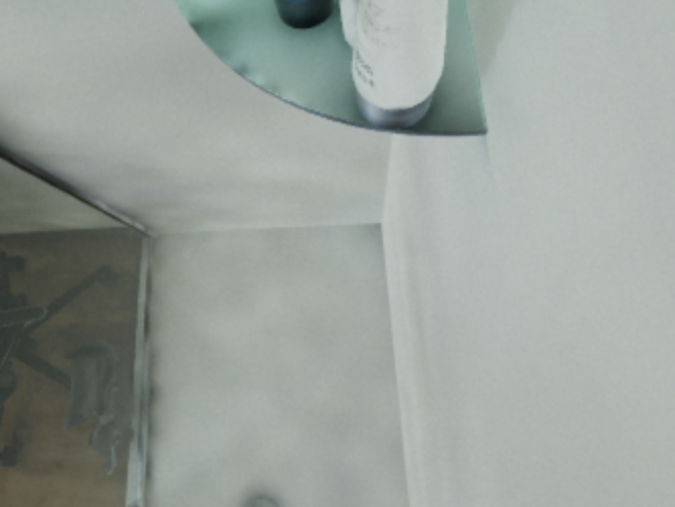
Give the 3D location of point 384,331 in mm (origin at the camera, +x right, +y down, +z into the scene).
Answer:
(99, 196, 1499)

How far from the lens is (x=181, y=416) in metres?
1.475

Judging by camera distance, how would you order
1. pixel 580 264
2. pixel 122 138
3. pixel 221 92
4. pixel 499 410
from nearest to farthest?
pixel 580 264 → pixel 499 410 → pixel 221 92 → pixel 122 138

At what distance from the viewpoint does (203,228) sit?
4.977ft

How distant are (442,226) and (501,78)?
228 mm

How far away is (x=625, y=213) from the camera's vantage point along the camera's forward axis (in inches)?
6.59

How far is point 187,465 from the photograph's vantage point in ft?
4.774

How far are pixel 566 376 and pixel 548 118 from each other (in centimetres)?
9.9

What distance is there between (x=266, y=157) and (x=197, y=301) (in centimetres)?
72.1

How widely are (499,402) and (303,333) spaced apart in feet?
3.871

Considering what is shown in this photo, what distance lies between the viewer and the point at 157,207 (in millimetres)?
1262

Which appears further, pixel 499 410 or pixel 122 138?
pixel 122 138

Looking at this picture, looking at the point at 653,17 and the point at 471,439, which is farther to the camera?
the point at 471,439

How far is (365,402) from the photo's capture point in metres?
1.472

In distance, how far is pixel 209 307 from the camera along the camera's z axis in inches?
59.92

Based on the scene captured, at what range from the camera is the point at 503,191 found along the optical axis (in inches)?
11.17

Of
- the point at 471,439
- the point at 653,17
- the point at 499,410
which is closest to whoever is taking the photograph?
the point at 653,17

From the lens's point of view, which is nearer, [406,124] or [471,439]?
[406,124]

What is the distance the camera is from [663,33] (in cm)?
13.5

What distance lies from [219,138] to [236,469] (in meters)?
0.982

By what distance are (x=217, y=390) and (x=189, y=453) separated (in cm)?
18.2

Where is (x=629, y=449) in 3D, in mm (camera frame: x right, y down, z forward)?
(81, 55, 189)

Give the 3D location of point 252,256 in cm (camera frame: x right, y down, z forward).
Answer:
(-27.3, 0.3, 154.3)
